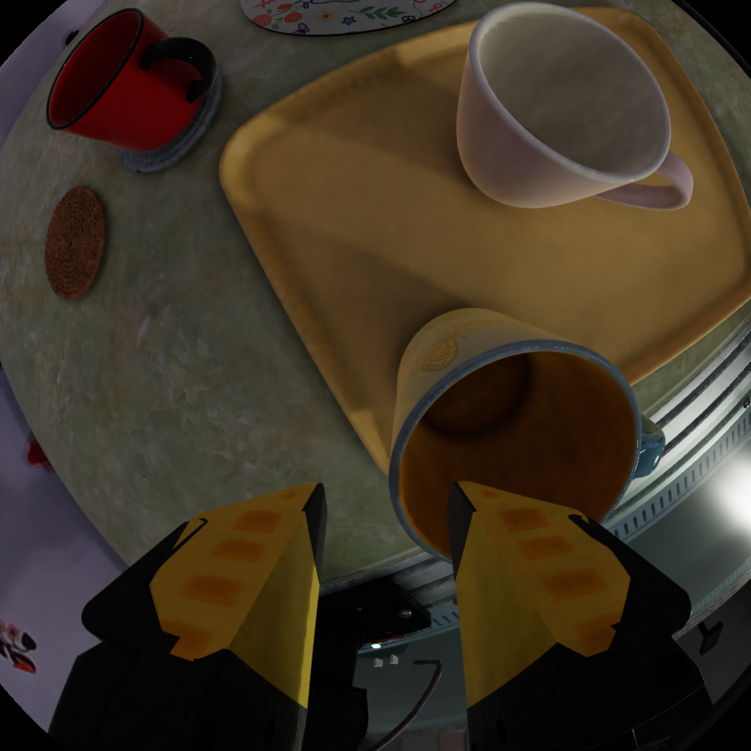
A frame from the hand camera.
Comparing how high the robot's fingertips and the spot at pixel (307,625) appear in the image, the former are higher.
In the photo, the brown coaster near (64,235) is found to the left of the gripper.
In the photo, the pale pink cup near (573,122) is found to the right of the gripper.
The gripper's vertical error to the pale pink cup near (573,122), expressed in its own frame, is 140 mm up.
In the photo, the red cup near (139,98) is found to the left of the gripper.
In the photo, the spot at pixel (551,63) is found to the right of the gripper.
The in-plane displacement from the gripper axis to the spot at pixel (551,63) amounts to 76 mm right and 161 mm up.
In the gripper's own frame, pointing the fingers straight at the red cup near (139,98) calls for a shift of 139 mm left and 167 mm up.
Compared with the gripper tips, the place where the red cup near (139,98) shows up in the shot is higher.
